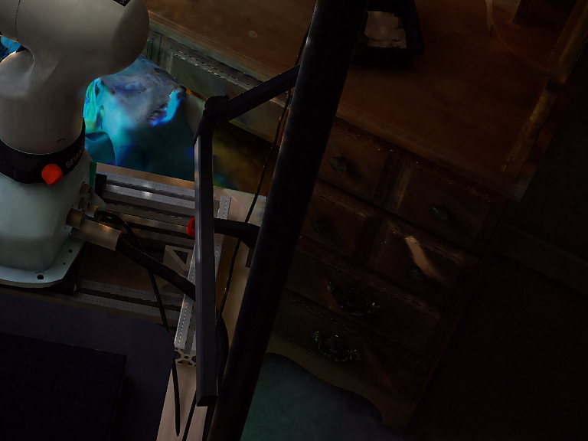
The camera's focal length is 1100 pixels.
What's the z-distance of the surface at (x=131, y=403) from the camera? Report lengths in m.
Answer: 1.11 m
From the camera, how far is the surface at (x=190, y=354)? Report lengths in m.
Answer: 1.40 m
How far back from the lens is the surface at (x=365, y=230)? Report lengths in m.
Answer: 1.92 m
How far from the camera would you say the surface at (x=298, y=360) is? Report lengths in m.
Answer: 2.27 m
